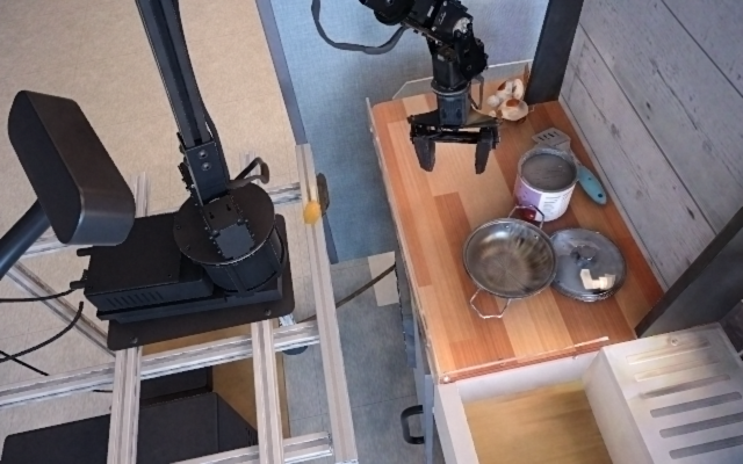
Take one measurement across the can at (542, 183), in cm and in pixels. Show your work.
Real span ≈ 6.9 cm
Opposite edges: (534, 205), (556, 148)
Span in pixels = √((556 - 534)² + (205 - 148)²) = 61 px
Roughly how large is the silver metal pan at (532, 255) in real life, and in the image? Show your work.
Real span ≈ 9.5 cm
Opposite edges: (472, 280), (550, 240)
Span in pixels = √((550 - 472)² + (280 - 240)²) = 88 px
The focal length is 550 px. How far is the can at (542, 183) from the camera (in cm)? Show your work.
Depth = focal length · real span / span in pixels = 550 · 6.9 / 61 = 62.2 cm
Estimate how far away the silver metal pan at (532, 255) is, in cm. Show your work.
Depth = focal length · real span / span in pixels = 550 · 9.5 / 88 = 59.4 cm
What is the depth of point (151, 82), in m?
1.63
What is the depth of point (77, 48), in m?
1.76
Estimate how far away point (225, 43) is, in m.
1.70
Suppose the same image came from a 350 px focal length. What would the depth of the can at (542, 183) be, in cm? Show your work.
Depth = focal length · real span / span in pixels = 350 · 6.9 / 61 = 39.6 cm
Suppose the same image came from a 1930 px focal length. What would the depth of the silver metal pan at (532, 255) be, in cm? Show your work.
Depth = focal length · real span / span in pixels = 1930 · 9.5 / 88 = 208.4 cm
